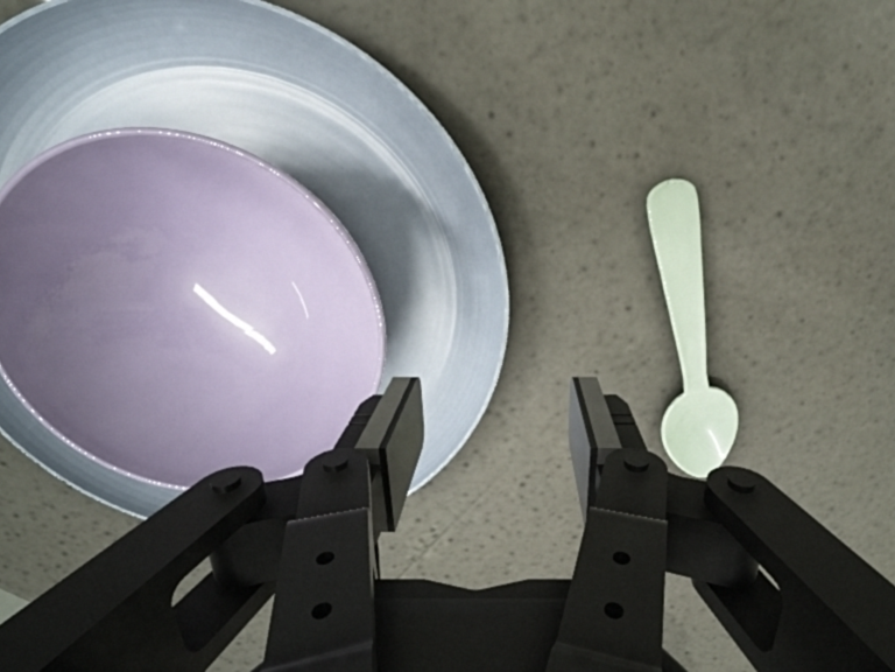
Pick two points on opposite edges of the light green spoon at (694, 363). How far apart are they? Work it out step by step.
Actual span: about 15.7 cm
Opposite edges: (683, 179), (702, 476)
Apparent span = sqrt((702 - 683)^2 + (476 - 179)^2) = 298 px
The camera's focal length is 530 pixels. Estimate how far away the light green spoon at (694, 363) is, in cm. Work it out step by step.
Depth = focal length * actual span / apparent span = 530 * 15.7 / 298 = 27.9 cm
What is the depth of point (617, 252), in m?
0.25
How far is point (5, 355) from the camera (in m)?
0.19
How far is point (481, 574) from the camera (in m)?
0.32
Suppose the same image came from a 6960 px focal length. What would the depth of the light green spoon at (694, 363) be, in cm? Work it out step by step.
Depth = focal length * actual span / apparent span = 6960 * 15.7 / 298 = 366.7 cm
